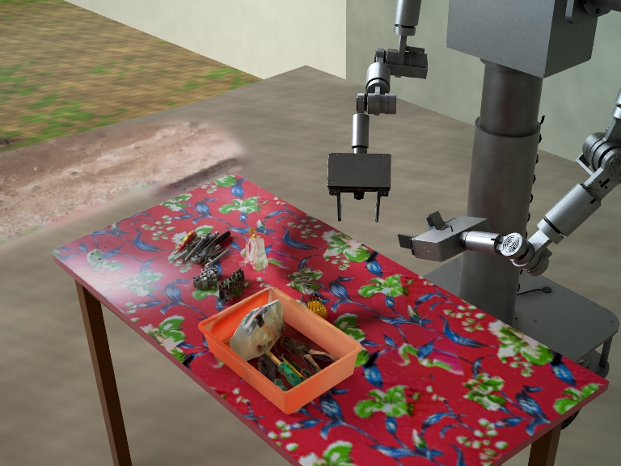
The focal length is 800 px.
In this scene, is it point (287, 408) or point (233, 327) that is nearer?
point (287, 408)

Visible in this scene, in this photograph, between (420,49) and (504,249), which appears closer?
(504,249)

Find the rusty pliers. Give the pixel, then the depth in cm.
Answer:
[288, 342], 165.9 cm

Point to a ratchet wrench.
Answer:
[196, 260]

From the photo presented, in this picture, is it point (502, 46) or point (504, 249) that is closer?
point (504, 249)

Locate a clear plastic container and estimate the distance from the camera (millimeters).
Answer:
(252, 264), 1920 millimeters

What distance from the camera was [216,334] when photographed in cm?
168.3

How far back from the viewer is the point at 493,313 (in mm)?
2162

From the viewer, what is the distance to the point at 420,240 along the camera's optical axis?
1694mm

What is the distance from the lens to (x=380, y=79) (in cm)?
203.6

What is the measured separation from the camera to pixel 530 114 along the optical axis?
1.881 meters

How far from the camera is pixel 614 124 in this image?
1.552m

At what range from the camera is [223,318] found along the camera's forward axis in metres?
1.683

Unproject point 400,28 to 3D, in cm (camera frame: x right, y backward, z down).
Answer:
(23.7, -211.3, -53.7)

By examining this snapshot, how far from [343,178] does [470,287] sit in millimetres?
496

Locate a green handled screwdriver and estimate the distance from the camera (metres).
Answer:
[287, 370], 1.583 metres

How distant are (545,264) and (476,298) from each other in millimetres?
563

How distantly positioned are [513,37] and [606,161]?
38.5 centimetres

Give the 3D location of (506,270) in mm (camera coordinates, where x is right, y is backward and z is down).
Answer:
(511, -2093, 98)

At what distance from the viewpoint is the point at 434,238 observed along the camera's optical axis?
168.3 cm

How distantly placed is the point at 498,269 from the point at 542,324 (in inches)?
11.38
